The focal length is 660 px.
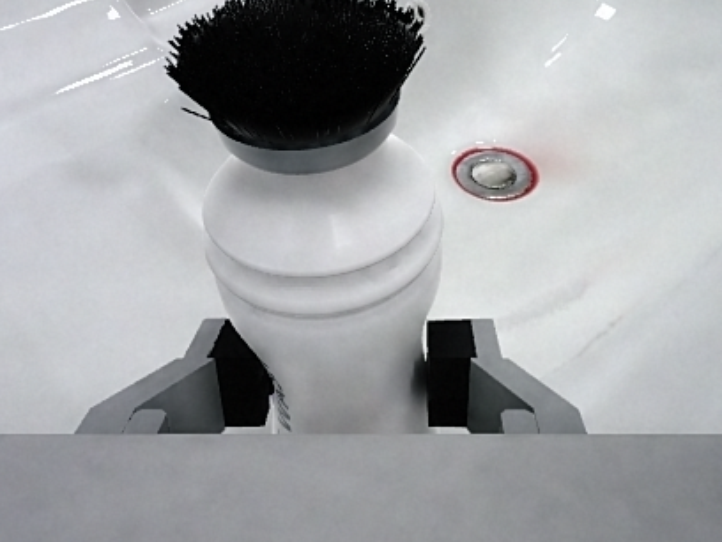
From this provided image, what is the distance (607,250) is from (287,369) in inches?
13.04

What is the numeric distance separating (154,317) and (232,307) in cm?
17.0

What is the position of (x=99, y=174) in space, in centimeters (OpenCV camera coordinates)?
(-13.0, -4.9, 34.1)

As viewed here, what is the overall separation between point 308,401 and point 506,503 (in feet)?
0.170

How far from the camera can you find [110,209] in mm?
320

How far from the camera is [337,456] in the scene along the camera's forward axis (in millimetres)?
95

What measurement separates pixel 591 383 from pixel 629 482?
0.510ft

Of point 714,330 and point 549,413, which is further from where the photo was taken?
point 714,330

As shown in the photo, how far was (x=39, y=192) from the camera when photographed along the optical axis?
33.2 cm

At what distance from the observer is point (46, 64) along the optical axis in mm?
402

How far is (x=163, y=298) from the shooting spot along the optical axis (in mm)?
277

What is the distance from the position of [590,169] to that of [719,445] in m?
0.456

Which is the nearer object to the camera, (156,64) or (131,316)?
(131,316)

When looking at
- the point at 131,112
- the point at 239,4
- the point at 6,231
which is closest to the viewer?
the point at 239,4

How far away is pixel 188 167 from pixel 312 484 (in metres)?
0.336

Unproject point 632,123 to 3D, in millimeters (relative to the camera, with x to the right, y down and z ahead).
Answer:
(231, -125, 545)

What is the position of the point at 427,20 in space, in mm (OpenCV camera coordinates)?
(52, -195, 508)

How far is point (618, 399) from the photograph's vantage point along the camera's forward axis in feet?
0.735

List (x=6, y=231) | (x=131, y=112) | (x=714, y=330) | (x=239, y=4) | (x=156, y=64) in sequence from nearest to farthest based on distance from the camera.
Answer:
(x=239, y=4) < (x=714, y=330) < (x=6, y=231) < (x=131, y=112) < (x=156, y=64)

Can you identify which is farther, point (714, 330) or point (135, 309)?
point (135, 309)

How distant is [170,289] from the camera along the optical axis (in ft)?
0.919

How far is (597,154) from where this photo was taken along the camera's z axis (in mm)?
528

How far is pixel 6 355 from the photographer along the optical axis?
249 millimetres
